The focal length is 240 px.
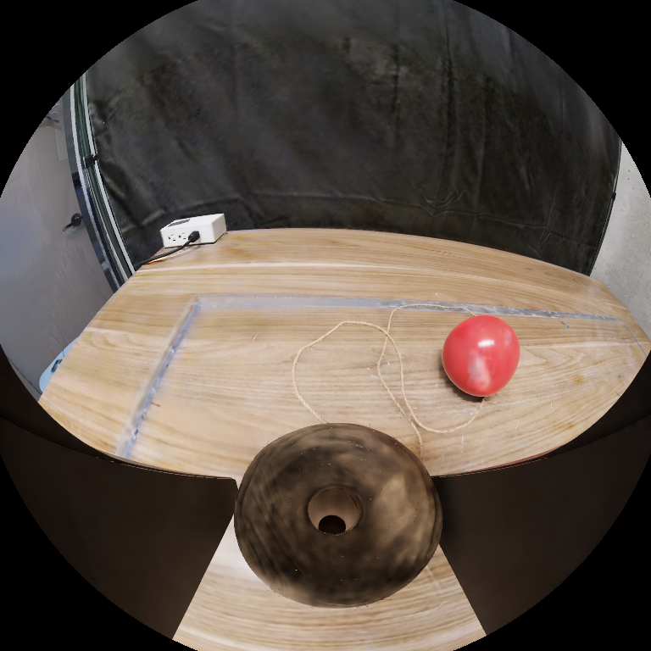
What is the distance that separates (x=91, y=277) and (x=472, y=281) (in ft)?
6.50

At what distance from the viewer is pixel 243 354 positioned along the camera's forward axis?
235mm

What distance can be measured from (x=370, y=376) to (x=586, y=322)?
0.51 meters

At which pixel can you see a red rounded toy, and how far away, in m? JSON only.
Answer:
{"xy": [497, 351], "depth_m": 0.158}

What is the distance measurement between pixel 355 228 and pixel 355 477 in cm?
51.7

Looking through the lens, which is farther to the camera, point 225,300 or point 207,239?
point 207,239

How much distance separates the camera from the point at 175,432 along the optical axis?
0.545 feet

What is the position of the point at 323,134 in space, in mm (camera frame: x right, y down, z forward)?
(-4, -361, 355)

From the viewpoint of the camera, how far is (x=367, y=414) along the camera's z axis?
19.0 centimetres

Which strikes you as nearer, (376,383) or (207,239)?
(376,383)

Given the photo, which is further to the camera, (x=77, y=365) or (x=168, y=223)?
(x=168, y=223)

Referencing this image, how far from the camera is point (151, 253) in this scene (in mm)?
519

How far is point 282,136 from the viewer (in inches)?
14.09

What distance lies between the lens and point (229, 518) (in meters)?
0.07

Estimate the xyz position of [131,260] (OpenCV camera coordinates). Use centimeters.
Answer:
(-54.5, -18.3, 50.7)

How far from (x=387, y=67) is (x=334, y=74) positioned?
99 millimetres

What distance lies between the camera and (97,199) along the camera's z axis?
336 millimetres

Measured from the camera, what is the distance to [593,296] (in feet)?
1.25

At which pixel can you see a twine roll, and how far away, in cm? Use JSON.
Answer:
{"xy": [396, 509], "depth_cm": 5.6}

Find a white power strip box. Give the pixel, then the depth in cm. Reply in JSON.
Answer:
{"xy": [180, 236], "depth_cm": 42.9}
